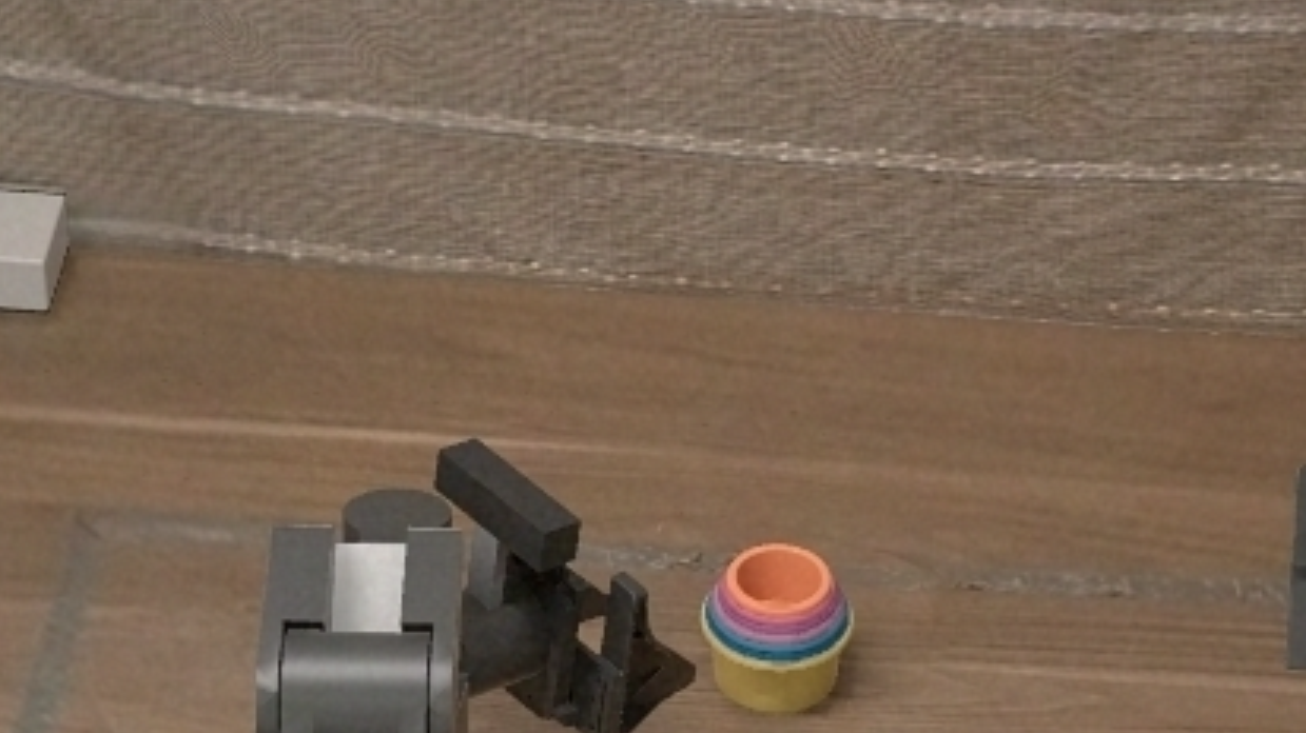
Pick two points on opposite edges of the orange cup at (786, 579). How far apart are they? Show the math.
Physical size ≈ 5.9 cm
Edge pixels: (727, 579), (831, 579)
Size in pixels = 831 - 727 = 104 px
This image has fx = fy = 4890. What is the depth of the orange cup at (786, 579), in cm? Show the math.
Depth = focal length * physical size / size in pixels = 4890 * 5.9 / 104 = 277.4 cm
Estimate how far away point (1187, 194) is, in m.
3.029
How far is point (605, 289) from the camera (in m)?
3.092
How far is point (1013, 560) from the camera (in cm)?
288.7
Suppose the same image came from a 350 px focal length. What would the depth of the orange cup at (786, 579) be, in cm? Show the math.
Depth = focal length * physical size / size in pixels = 350 * 5.9 / 104 = 19.9 cm
